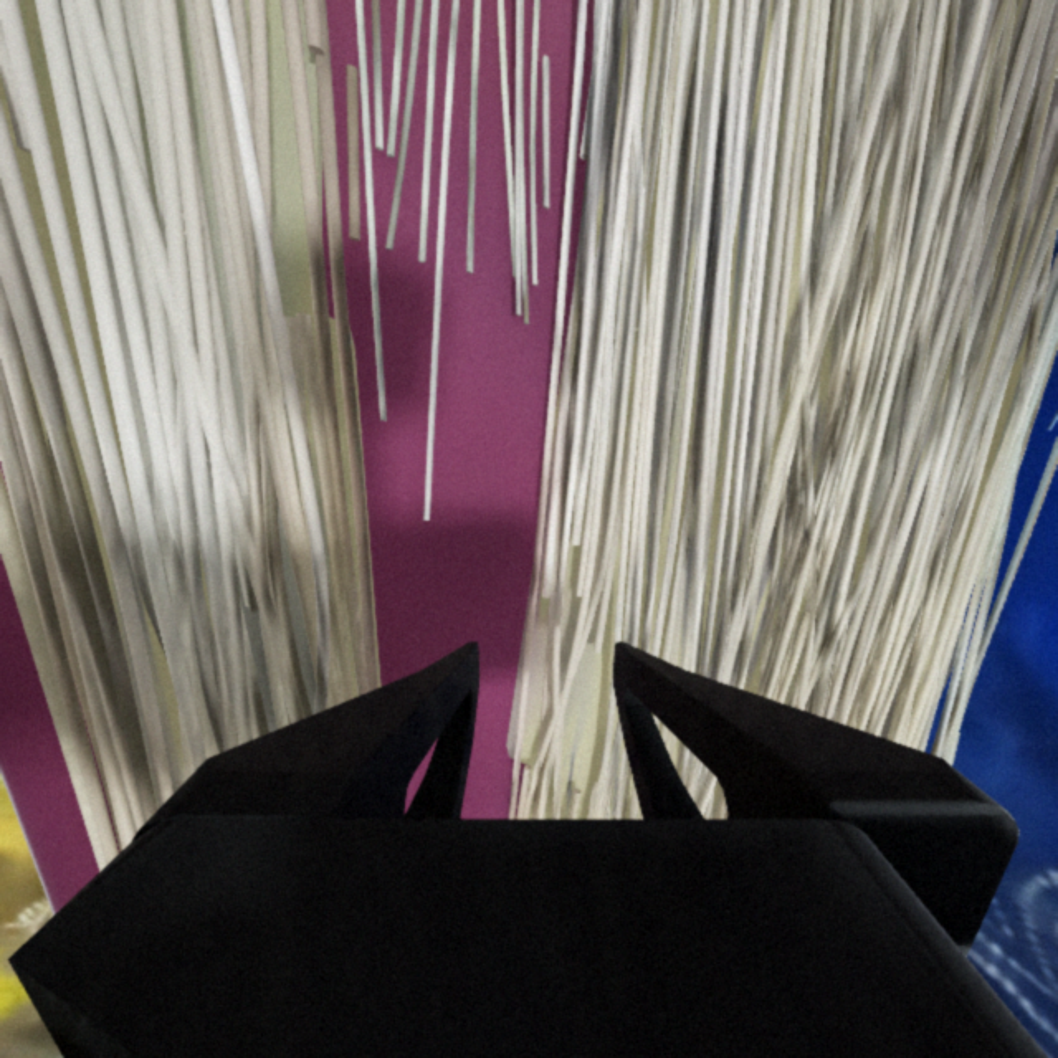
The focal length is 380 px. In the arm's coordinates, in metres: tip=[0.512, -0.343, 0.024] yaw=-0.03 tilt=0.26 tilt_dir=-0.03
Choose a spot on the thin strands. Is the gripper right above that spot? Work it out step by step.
Thin strands: pixel (791, 35)
Spot straight below the gripper: (514, 600)
Offset right in the image ~ 0.084 m
Offset up in the image ~ 0.182 m
Image right, in the arm's axes = (cos(yaw), sin(yaw)) = (cos(-0.03), sin(-0.03)) = (1.000, -0.030)
Image up, in the arm's axes = (-sin(yaw), cos(yaw)) = (0.030, 1.000)
Move = offset right * image right + offset up * image up = 0.084 * (1.000, -0.030) + 0.182 * (0.030, 1.000) = (0.089, 0.179) m
New position = tip + move = (0.512, -0.343) + (0.089, 0.179) = (0.601, -0.164) m
Distance to move = sqrt(0.089**2 + 0.179**2) = 0.200 m
Lined up (within 0.02 m)? 0.200 >= 0.02, so no
